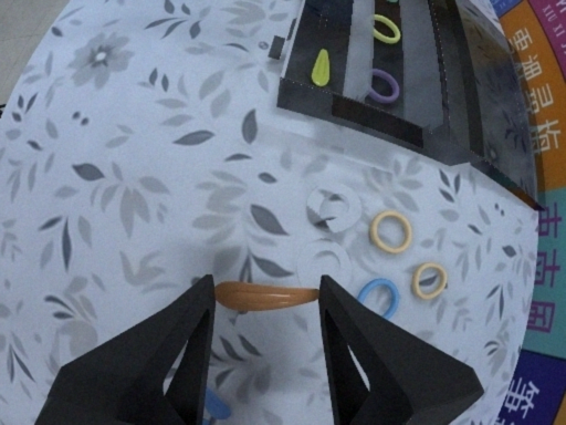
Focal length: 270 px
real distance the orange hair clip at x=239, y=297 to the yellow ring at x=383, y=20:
32.2 cm
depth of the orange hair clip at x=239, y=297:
11.1 cm
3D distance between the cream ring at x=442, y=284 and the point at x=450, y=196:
8.9 cm
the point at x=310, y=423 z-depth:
19.1 cm
